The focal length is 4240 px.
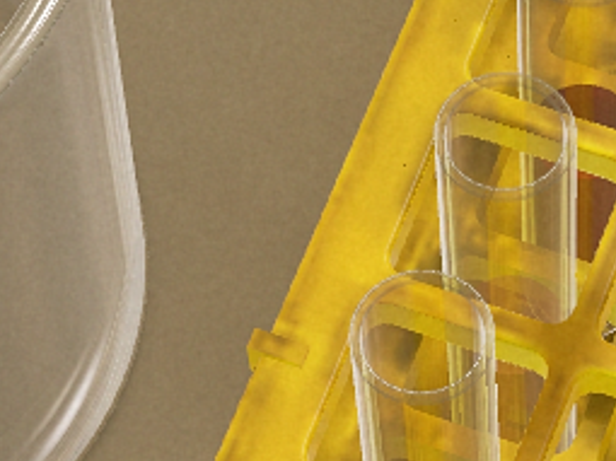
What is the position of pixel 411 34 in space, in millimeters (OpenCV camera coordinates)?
(9, -18, 387)

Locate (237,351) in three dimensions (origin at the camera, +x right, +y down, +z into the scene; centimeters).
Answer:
(-0.7, 1.3, 44.5)

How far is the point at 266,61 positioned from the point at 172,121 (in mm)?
12

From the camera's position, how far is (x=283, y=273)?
44.9cm

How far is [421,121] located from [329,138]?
0.07 m

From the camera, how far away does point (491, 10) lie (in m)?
0.39

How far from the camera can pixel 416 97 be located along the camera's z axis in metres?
0.39

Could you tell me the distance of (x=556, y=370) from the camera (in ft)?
1.22

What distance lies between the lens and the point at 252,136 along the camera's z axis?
457mm

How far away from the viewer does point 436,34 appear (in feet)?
1.27

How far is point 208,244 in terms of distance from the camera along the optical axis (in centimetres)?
45.1

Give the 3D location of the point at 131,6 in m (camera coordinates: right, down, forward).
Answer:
(-0.019, -0.025, 0.465)

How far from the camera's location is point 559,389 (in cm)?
37.1

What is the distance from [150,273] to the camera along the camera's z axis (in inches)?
17.71
